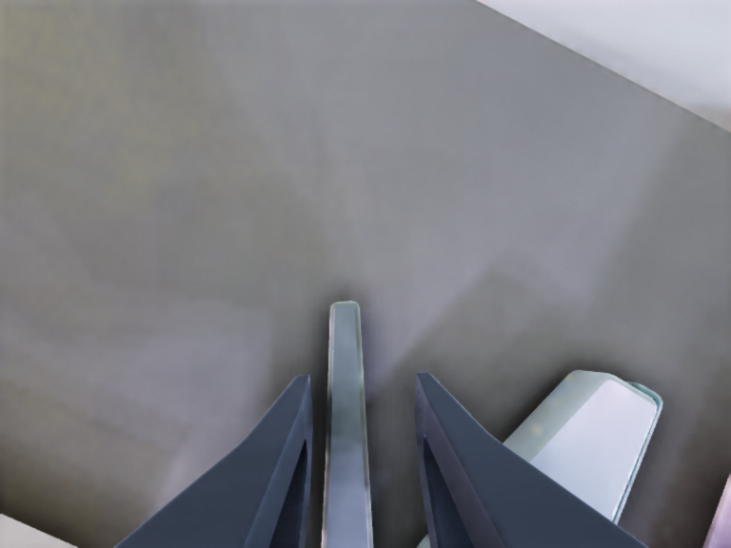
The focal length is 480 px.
- How far away does point (593, 271) sit from the point where this was shot? Roughly is fine.
- Roughly 14 centimeters from the viewpoint.
- From where this photo was taken, how far away is point (157, 1)? Roughly is fine.
- It's roughly 15 centimeters from the lens.
- Give me the depth of point (623, 191). Roughly is fine.
- Roughly 15 centimeters.
- Depth to point (260, 280), please. Roughly is fine.
- Estimated at 14 centimeters.
- Tell me the distance between the camera and point (221, 317). Roughly is fine.
- I'd estimate 14 centimeters.
- Looking at this photo, what's the depth of point (222, 254)? Roughly is fine.
- It's about 14 centimeters away.
